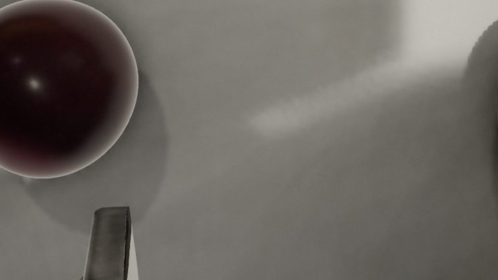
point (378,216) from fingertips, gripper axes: 4.2 cm to the right; 3.9 cm down; 9.2 cm forward
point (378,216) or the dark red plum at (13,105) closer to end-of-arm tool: the dark red plum at (13,105)
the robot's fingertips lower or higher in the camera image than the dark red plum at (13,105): lower
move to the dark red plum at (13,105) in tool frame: 6.9 cm to the left; 1.4 cm up; 4.3 cm forward
